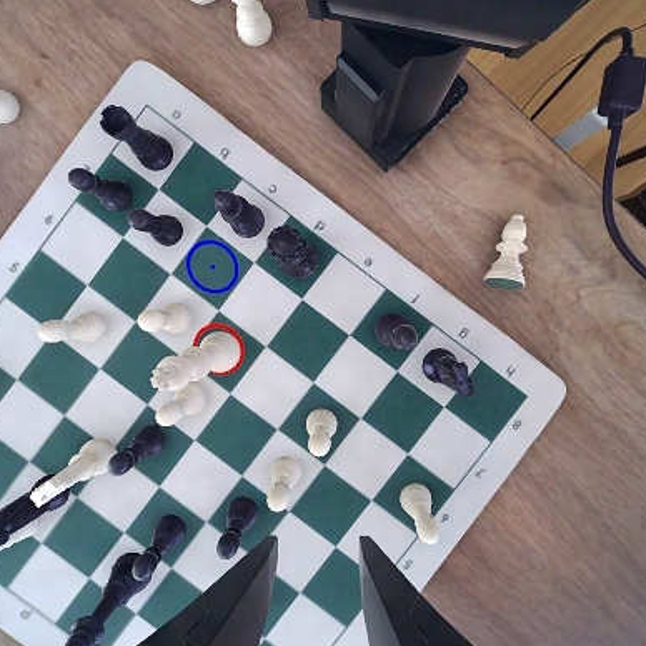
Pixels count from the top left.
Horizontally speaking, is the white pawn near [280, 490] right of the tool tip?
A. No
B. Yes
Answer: A
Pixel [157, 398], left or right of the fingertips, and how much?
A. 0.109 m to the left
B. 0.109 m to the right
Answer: A
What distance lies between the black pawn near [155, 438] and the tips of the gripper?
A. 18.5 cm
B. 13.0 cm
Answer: B
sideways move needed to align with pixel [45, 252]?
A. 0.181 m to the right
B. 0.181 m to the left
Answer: B
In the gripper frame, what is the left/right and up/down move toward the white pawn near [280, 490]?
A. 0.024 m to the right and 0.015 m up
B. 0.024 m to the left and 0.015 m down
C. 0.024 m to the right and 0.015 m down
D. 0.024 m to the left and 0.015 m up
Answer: B
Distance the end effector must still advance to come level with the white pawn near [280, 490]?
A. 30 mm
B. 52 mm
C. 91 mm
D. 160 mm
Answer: B
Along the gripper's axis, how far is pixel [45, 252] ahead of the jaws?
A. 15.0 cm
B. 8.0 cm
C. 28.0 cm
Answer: B
